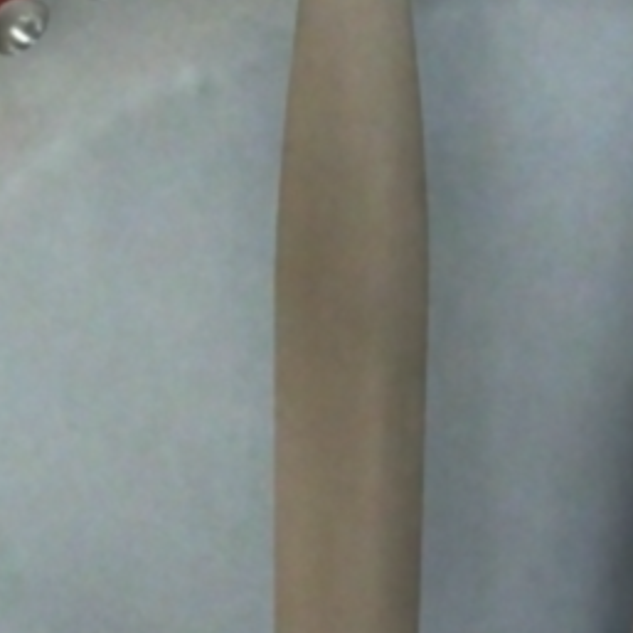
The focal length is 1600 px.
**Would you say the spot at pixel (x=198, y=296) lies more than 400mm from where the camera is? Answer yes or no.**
No.

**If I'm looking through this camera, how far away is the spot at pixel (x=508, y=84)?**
I'd say 192mm.

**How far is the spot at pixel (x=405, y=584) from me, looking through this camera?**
I'd estimate 162mm.

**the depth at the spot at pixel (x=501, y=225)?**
It's about 196mm away.

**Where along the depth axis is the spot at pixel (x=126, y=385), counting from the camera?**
199mm or so.

